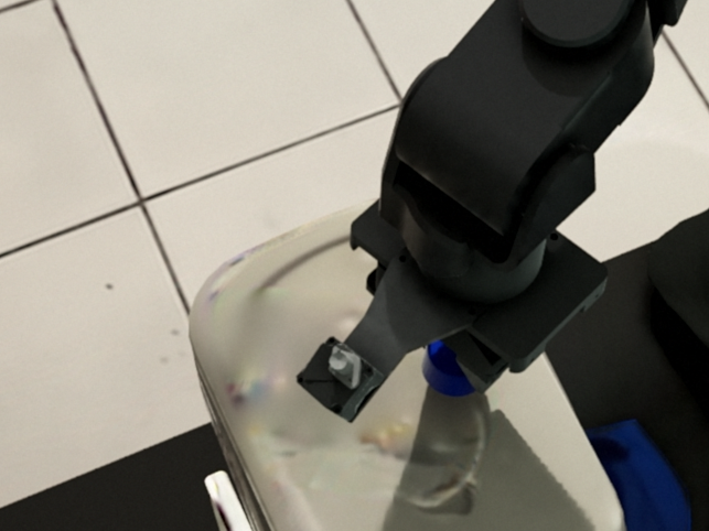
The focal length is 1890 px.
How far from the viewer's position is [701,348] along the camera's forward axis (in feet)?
3.83

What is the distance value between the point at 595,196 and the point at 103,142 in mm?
549

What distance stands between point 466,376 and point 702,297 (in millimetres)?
318

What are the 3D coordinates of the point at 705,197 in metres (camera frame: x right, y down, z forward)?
(0.380, -0.074, 2.036)

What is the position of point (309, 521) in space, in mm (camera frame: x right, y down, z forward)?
(-22, 123, 905)

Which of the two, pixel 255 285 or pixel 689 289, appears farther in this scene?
pixel 689 289

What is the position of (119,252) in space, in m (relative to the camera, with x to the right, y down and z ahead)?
(-0.252, -0.014, 2.039)

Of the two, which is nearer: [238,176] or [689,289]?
[689,289]

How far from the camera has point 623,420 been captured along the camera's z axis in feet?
3.76

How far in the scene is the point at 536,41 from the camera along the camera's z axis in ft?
2.44

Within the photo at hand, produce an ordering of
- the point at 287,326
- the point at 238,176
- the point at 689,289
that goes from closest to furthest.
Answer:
the point at 287,326, the point at 689,289, the point at 238,176

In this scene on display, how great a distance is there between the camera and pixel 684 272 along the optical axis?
45.51 inches

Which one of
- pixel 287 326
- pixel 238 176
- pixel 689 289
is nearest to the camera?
pixel 287 326

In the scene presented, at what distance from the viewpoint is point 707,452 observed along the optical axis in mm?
1133

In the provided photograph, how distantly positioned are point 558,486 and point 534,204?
211mm

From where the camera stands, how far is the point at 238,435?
92.9cm

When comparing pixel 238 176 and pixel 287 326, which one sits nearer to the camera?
pixel 287 326

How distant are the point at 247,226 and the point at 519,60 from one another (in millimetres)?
1314

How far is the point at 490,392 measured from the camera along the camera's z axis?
0.93 metres

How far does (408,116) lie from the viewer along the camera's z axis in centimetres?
75.6

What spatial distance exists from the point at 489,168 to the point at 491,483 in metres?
0.22

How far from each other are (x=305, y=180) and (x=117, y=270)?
0.748 ft

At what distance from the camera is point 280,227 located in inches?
80.50
